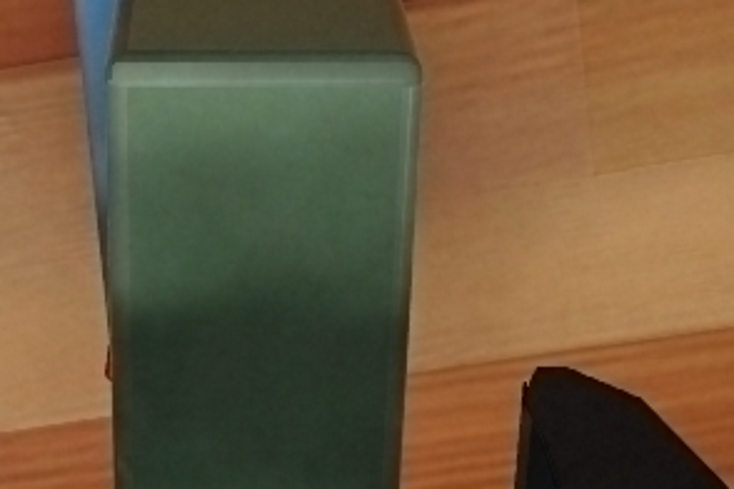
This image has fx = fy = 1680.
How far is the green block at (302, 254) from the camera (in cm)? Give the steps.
Physical size ≈ 3.0 cm
Endpoints: (107, 254), (413, 254)
Size in pixels = 413 - 107 = 306 px
Distance = focal length * physical size / size in pixels = 1680 * 3.0 / 306 = 16.5 cm
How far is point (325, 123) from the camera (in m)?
0.16
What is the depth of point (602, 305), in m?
0.26
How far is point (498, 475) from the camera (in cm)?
27.8
